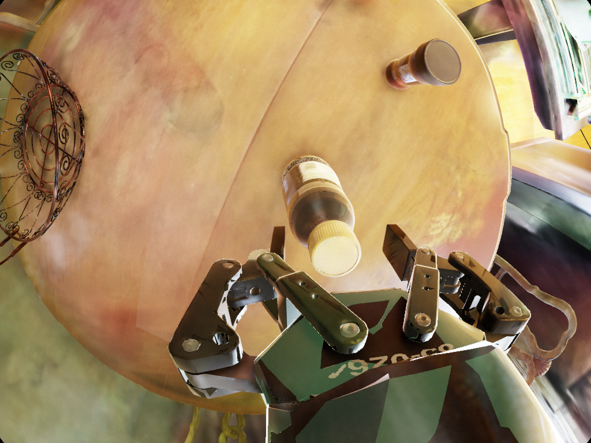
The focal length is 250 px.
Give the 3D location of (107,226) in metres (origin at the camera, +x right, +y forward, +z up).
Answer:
(-0.329, 0.357, -0.010)

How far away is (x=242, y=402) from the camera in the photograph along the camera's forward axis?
58.1 centimetres

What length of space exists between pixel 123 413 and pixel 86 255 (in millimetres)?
1443

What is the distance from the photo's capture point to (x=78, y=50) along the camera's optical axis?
233mm

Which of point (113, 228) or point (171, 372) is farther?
point (171, 372)

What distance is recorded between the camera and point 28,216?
1.095 feet

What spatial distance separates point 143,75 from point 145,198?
0.188m

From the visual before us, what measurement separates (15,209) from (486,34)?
1236mm

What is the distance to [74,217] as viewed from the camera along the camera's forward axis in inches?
13.58

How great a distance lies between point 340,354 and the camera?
0.068 metres

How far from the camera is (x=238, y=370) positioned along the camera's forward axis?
0.070 meters

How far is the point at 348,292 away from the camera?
0.323ft

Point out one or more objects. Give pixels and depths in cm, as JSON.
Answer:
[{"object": "dark round basket", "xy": [67, 89], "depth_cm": 24.9}, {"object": "wooden chair", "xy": [541, 364], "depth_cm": 49.5}]

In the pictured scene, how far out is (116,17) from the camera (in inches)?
8.83

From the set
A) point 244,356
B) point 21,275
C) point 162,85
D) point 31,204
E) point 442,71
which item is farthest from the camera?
point 21,275

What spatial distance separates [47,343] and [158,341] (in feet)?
3.377

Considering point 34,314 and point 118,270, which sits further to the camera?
point 34,314

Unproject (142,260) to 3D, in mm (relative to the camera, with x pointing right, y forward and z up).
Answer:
(-270, 385, -69)
